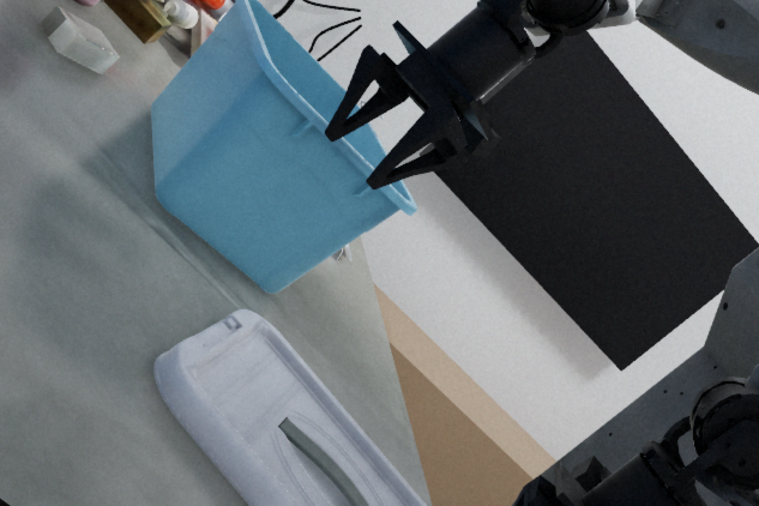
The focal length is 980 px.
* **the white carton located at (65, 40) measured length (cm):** 8
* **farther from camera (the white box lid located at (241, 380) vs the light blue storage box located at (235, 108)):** light blue storage box
